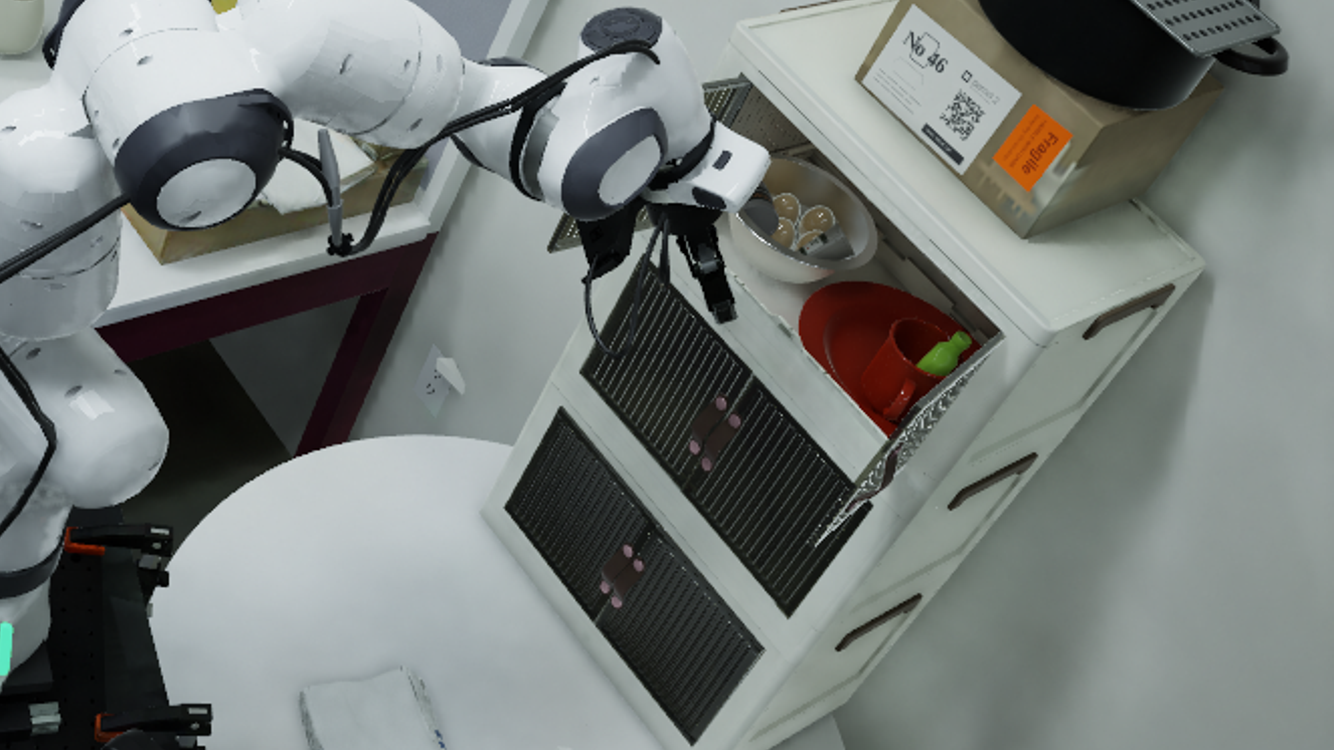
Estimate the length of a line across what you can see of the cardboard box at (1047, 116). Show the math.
Actual span ~ 32.9 cm
Edges: (885, 22), (1154, 179)
Span in the image = sqrt((1154 - 885)**2 + (179 - 22)**2) = 311 px
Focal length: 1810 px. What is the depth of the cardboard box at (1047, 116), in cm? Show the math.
Depth = focal length * actual span / span in the image = 1810 * 32.9 / 311 = 191.5 cm
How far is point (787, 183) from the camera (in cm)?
212.2
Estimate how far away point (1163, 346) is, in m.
1.961
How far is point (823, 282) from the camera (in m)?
2.086
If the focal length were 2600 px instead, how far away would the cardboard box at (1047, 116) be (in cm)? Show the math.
Depth = focal length * actual span / span in the image = 2600 * 32.9 / 311 = 275.0 cm
